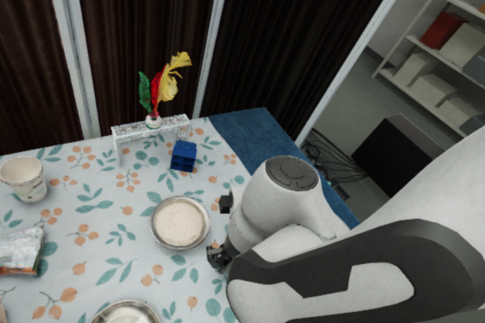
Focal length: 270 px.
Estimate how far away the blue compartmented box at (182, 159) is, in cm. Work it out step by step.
Actual span ≈ 8.4 cm
Opposite edges: (180, 170), (186, 141)
Apparent span = √((186 - 180)² + (170 - 141)²) = 30 px
Depth = focal length · actual span / apparent span = 270 · 8.4 / 30 = 75.6 cm
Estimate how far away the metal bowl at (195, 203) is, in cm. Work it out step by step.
Actual span ≈ 13.5 cm
Opposite edges: (149, 223), (209, 223)
Apparent span = 209 - 149 = 60 px
Depth = focal length · actual span / apparent span = 270 · 13.5 / 60 = 60.8 cm
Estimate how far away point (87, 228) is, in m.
0.588
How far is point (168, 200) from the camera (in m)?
0.639
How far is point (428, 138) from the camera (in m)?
1.802
